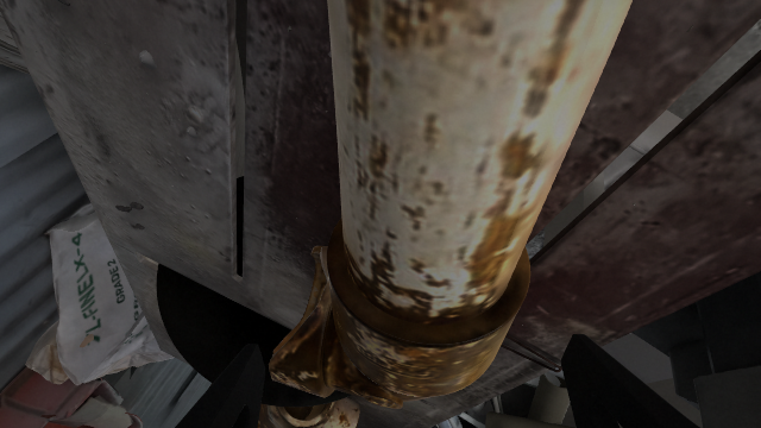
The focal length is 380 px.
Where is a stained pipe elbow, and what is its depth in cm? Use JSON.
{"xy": [403, 304], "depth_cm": 14.4}
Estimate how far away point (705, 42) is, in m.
0.128
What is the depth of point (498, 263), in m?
0.131
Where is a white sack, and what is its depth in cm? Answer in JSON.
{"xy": [81, 310], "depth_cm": 79.0}
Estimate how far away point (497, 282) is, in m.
0.143
